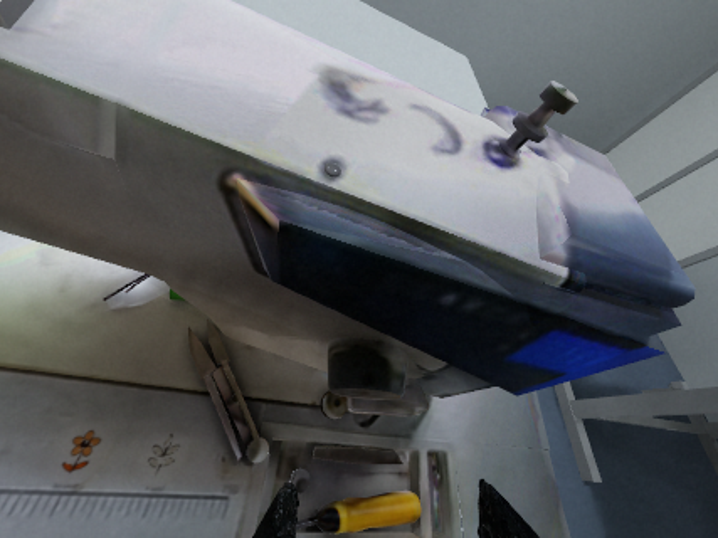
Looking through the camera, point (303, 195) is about 0.092 m away.
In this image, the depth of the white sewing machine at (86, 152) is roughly 0.076 m.
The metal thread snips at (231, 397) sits 0.226 m from the camera.
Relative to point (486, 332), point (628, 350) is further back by 0.021 m.
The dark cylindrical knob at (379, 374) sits 0.159 m from the camera.
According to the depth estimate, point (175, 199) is 0.090 m from the camera.
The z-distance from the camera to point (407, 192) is 0.099 m.
